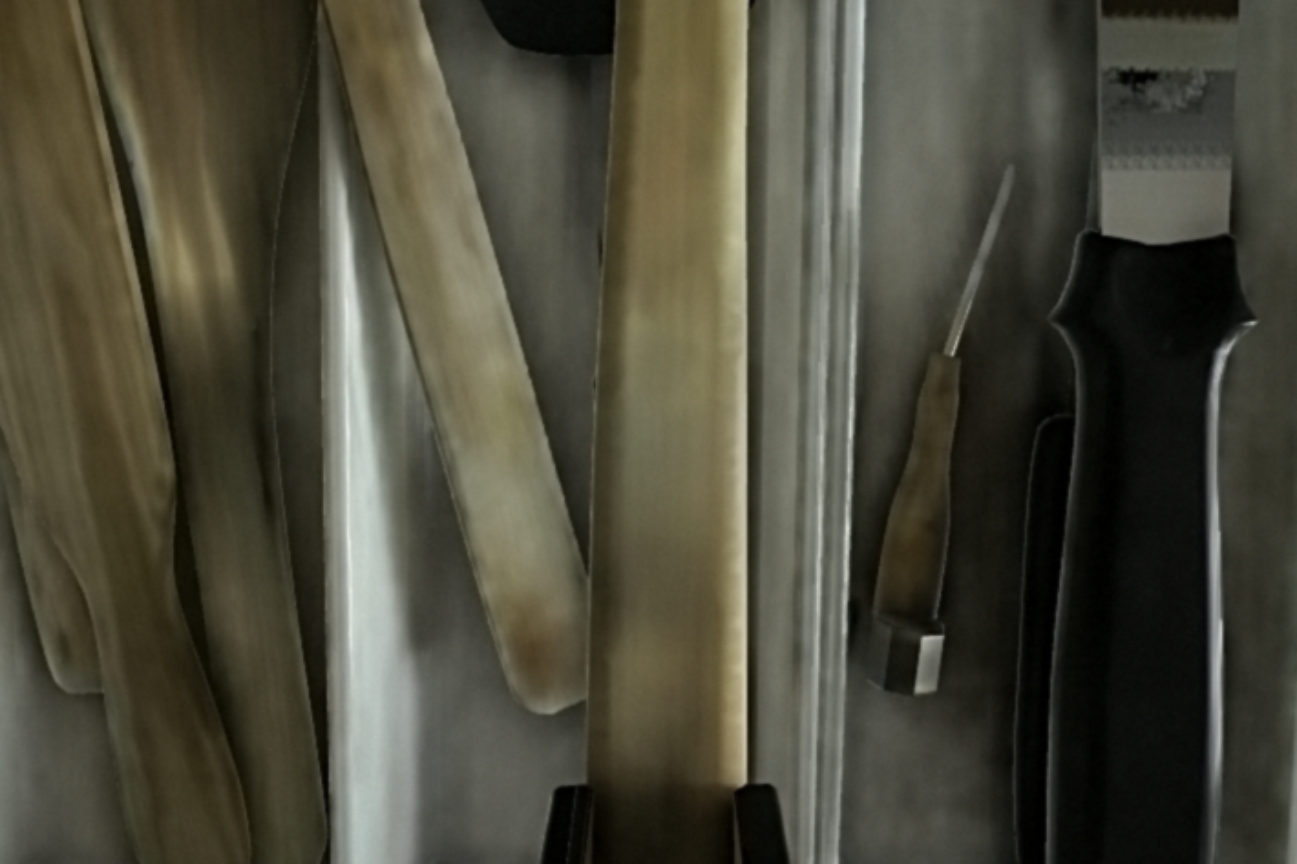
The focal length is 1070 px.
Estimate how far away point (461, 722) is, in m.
0.254
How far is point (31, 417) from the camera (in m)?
0.217
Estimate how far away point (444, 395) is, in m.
0.210
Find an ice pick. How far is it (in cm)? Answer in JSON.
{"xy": [912, 621], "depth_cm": 23.5}
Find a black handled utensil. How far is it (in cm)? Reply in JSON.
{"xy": [1159, 139], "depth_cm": 19.2}
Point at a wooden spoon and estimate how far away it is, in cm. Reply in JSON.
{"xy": [667, 231], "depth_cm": 14.9}
